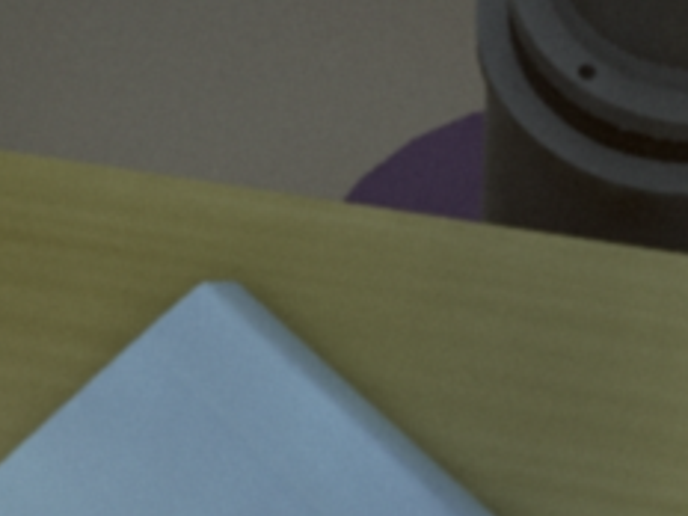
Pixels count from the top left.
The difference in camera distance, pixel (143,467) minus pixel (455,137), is -56.1 cm.
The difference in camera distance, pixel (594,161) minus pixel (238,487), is 5.9 cm.
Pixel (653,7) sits 22.6 cm from the camera.
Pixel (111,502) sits 21.3 cm from the camera.
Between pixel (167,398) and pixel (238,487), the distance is 3.5 cm.
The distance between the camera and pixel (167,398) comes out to 22.3 cm.
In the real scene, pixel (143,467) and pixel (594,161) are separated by 18.7 cm, point to point.
